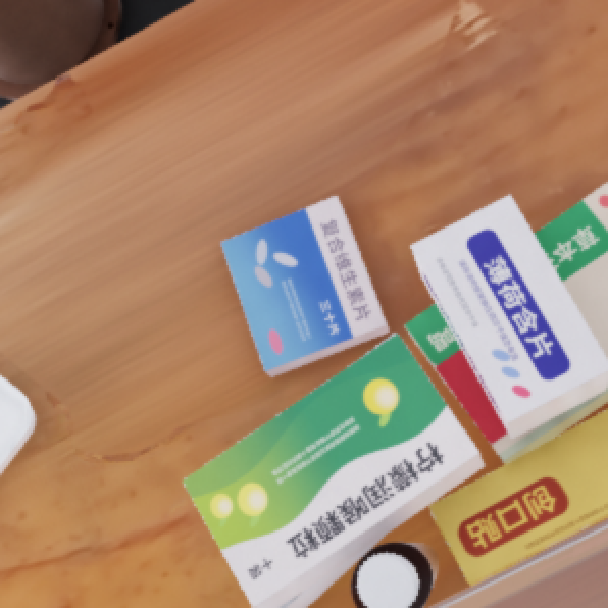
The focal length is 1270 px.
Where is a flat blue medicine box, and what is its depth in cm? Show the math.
Position in the image: (323, 284)
Edge pixels: (277, 219), (328, 354)
Span in pixels = sqrt((328 - 277)^2 + (354 - 219)^2) = 144 px
True span ≈ 9.0 cm
Distance = focal length * true span / span in pixels = 1270 * 9.0 / 144 = 79.4 cm
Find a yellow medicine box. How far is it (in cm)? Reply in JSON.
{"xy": [547, 496], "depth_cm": 71.1}
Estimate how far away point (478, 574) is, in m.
0.707
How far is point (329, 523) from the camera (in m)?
0.660
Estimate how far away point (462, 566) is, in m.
0.709
